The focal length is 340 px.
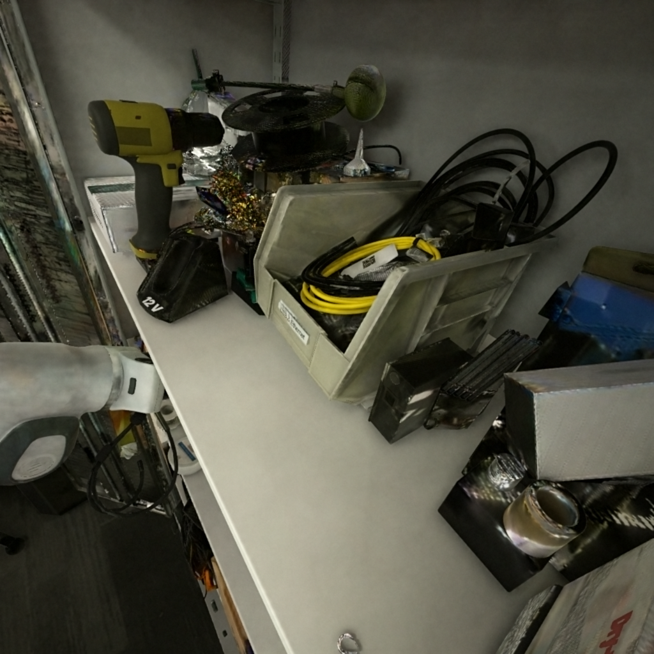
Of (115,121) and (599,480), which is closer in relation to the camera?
(599,480)

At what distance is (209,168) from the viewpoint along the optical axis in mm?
635

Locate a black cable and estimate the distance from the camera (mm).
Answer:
[492, 221], 303 mm

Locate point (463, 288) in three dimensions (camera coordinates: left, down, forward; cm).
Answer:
(-13.8, -3.9, 34.0)

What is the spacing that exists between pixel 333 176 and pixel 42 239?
0.600 metres

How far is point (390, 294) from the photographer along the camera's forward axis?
0.257 meters

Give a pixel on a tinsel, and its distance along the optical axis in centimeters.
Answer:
(239, 212), 45.3 centimeters

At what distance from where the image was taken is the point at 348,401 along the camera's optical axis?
35.1 cm

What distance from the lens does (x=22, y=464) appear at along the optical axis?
15.07 inches

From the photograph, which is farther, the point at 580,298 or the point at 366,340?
the point at 580,298

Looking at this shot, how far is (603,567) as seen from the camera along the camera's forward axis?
0.190 metres

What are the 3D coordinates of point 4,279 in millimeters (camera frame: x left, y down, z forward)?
(717, -106, 748)

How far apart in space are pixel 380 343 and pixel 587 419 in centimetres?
16.0

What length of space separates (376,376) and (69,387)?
0.350 meters

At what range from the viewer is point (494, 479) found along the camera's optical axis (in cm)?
25.7

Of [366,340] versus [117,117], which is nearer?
[366,340]

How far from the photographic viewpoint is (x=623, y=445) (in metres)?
0.222

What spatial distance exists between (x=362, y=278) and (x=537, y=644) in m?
0.314

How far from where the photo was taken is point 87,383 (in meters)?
0.407
